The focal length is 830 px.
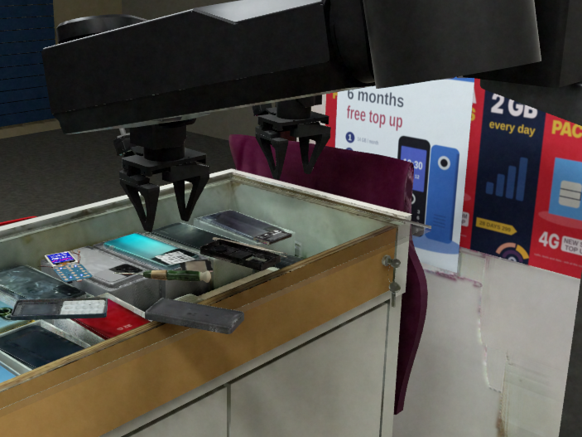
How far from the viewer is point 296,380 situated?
1.273 m

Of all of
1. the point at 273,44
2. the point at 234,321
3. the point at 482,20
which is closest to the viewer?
the point at 482,20

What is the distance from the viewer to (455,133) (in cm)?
180.2

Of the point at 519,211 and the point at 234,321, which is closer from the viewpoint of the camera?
the point at 234,321

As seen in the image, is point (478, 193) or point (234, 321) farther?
point (478, 193)

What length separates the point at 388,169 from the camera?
1.487m

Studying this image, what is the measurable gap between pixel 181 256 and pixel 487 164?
835 mm

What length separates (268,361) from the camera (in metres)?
1.218

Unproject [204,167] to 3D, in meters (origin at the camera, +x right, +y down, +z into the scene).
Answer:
(-0.120, -0.072, 1.156)

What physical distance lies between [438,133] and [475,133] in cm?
9.0

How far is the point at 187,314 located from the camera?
987 millimetres

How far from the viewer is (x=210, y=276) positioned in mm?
1107

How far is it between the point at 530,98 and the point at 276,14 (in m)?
0.234

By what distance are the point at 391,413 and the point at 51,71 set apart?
3.198ft

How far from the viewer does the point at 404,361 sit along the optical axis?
5.149ft

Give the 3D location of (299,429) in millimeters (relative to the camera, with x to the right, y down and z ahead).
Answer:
(13, 331, 1308)

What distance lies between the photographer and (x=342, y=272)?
4.224 ft
